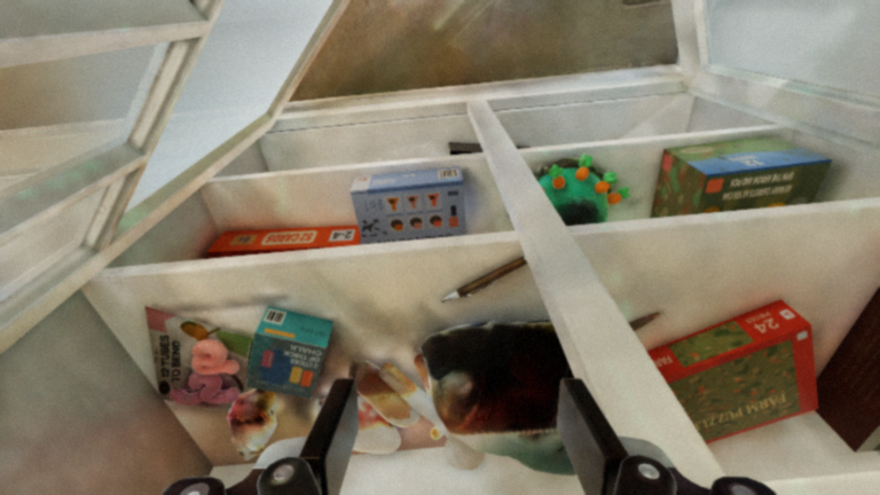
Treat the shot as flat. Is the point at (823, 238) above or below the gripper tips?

Above

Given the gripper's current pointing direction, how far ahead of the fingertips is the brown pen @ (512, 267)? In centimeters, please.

Around 30.3 centimeters

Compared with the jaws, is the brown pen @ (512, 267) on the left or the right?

Right

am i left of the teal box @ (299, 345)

No

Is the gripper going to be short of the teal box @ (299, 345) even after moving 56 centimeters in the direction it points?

No

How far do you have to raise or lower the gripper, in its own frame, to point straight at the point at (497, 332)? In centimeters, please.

Down by 12.8 centimeters

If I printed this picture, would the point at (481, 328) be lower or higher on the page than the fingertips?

Higher

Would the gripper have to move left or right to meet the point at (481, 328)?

Right

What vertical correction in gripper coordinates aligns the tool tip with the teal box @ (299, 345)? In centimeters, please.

Down by 13.8 centimeters

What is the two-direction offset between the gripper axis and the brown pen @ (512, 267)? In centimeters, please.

Right by 7.9 centimeters; down by 4.7 centimeters

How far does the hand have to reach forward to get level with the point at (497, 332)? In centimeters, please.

Around 29.8 centimeters

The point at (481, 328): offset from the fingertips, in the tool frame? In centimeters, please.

Right by 4.5 centimeters; down by 12.5 centimeters; forward by 30.6 centimeters

